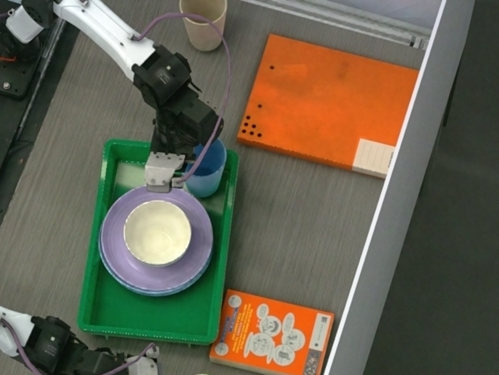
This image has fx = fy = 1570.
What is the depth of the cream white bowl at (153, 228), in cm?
287.8
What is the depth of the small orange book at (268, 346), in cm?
284.3
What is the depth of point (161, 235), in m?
2.825
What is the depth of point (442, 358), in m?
3.582
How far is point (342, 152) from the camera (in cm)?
290.6
